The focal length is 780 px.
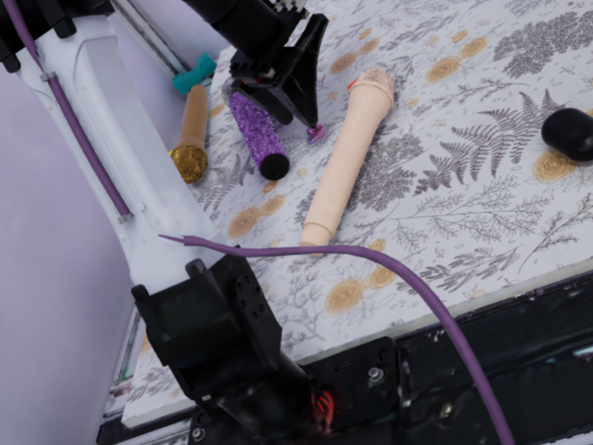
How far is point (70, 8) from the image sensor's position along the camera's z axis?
0.519m

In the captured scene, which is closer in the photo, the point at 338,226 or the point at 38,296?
the point at 338,226

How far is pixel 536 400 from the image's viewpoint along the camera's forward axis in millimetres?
522

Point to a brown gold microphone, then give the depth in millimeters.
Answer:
(195,164), 993 millimeters

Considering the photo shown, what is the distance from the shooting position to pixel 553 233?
0.613m

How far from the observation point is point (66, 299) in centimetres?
91.2

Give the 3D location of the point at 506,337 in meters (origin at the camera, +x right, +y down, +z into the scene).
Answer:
(0.154, 0.084, 0.574)

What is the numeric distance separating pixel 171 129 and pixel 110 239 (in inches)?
11.60

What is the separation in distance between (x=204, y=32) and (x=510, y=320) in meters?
0.865

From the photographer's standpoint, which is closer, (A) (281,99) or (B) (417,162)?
(B) (417,162)

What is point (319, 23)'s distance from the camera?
83.3cm

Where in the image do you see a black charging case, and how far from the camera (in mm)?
[581,132], 633 mm

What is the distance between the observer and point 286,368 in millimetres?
588

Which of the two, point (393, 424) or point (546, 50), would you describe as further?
point (546, 50)

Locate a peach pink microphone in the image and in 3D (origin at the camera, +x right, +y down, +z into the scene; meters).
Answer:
(357, 129), at (0.064, -0.097, 0.814)

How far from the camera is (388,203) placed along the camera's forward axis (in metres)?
0.760

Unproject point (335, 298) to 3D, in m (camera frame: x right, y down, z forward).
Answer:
(0.035, 0.069, 0.713)

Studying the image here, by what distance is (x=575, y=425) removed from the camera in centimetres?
49.5

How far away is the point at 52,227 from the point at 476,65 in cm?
52.6

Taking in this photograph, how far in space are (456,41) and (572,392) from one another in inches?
19.21
